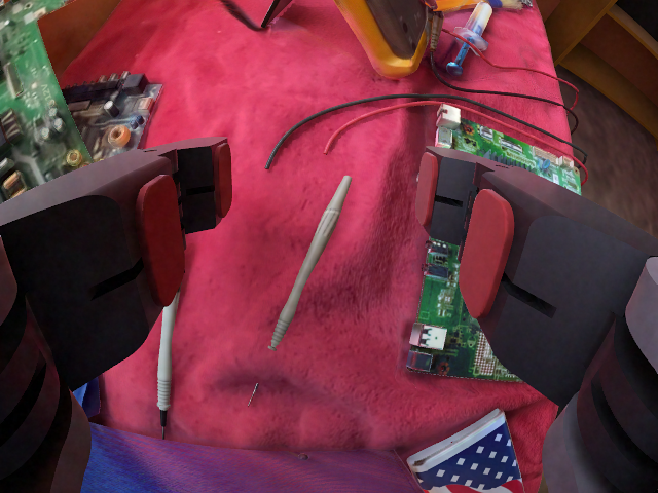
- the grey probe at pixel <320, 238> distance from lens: 7 inches
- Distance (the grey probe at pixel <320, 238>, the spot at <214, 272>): 3 inches
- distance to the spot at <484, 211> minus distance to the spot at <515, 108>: -6 inches
